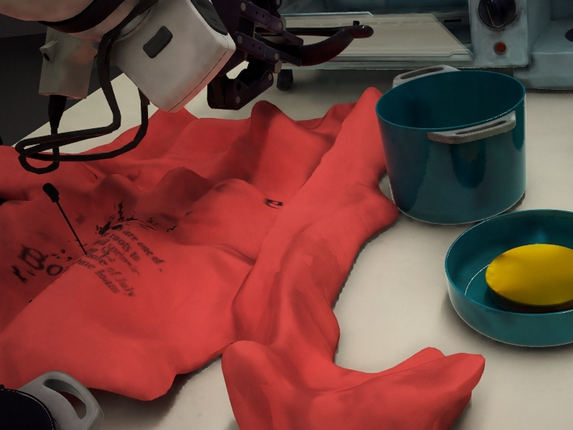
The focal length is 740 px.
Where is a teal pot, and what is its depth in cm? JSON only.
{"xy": [456, 124], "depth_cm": 62.5}
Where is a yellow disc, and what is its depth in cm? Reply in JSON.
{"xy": [529, 273], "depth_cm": 46.1}
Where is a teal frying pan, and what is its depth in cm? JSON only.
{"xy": [560, 225], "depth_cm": 49.9}
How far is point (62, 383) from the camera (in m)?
0.334
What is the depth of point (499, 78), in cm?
58.6
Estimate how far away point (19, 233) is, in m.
0.551
